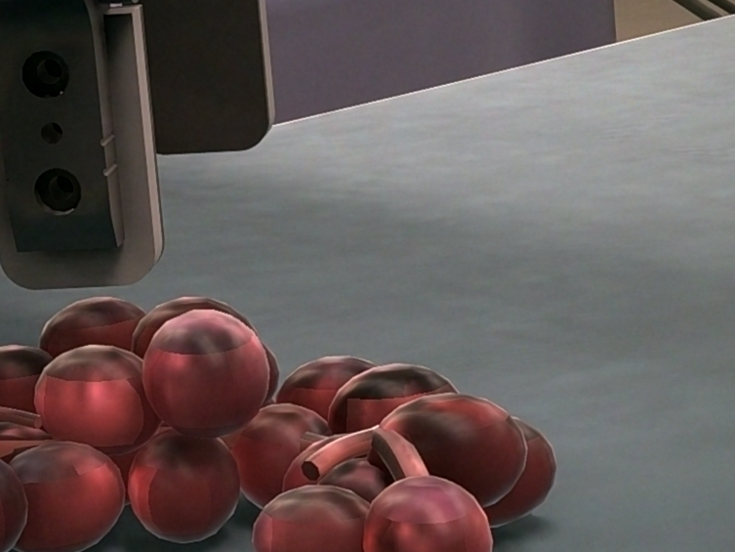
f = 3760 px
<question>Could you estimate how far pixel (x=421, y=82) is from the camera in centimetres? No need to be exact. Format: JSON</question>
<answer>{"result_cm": 109}</answer>
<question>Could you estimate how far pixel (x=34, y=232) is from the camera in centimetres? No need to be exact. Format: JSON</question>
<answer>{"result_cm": 51}</answer>
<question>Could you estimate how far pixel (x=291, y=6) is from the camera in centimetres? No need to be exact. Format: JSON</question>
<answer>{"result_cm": 106}</answer>
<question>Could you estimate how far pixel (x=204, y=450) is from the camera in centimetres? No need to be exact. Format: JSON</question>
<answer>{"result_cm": 55}</answer>
